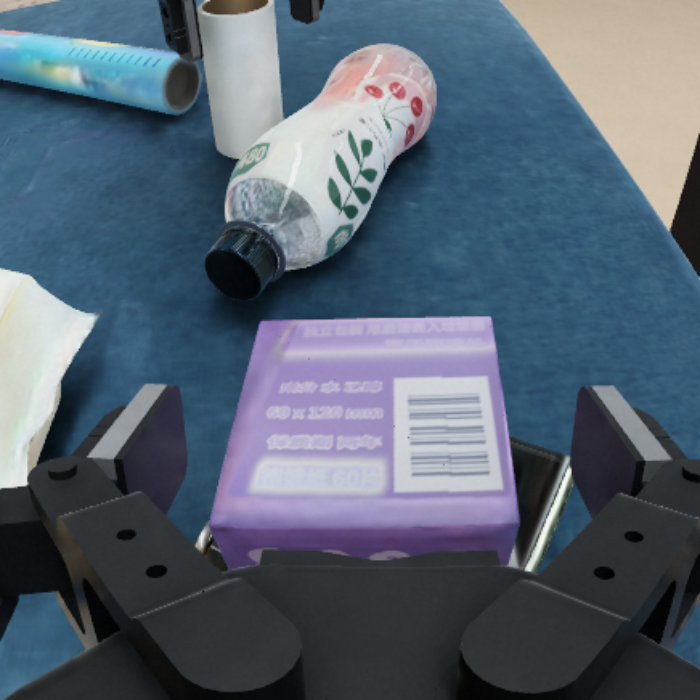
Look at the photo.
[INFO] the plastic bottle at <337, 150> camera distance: 12.7 inches
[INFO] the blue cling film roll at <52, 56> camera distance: 19.2 inches
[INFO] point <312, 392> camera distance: 7.1 inches
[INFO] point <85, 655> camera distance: 2.7 inches
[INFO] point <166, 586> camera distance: 2.8 inches
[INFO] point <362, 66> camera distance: 15.1 inches
